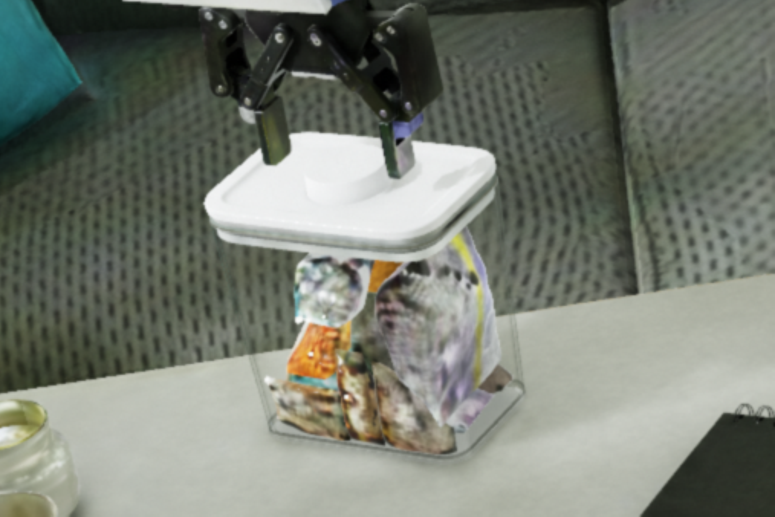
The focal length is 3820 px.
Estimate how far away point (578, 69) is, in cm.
288.4
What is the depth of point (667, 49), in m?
2.894
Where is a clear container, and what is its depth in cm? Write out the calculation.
Position in the image: (389, 323)
Edge pixels: (249, 355), (515, 314)
Size in the image = √((515 - 249)² + (355 - 314)²) = 269 px
True size ≈ 16.2 cm
Depth = focal length × true size / size in the image = 3820 × 16.2 / 269 = 230.1 cm
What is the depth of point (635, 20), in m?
2.955
